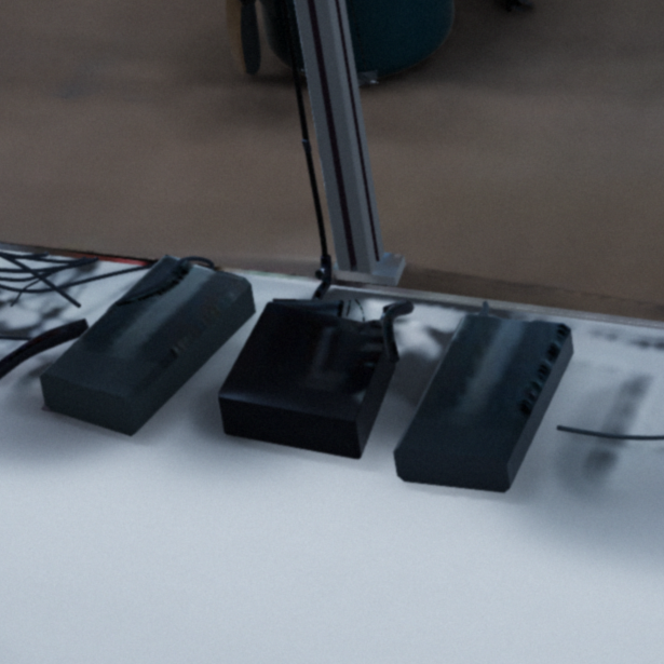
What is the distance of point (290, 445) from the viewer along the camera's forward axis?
4.29m

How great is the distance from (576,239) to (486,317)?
21.2cm

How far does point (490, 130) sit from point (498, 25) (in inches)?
8.77

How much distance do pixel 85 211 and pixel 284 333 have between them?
0.42 m

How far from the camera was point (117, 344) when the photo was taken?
14.415 ft

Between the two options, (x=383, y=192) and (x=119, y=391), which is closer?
(x=119, y=391)

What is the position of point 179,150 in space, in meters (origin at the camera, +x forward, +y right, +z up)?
(4.764, -0.176, 0.210)

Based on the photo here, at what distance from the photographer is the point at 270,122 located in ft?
15.70

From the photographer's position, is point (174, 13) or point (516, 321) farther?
point (174, 13)

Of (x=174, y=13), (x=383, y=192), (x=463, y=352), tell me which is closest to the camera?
(x=463, y=352)

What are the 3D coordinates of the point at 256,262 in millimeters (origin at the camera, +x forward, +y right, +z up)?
(4560, -84, 77)

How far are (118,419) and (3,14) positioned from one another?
2.903 feet

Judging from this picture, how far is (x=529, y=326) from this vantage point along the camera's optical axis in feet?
14.22

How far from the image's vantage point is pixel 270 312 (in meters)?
4.40

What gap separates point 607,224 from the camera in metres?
4.53

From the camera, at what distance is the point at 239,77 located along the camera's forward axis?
4.87 meters

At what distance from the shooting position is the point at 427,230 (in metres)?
4.57
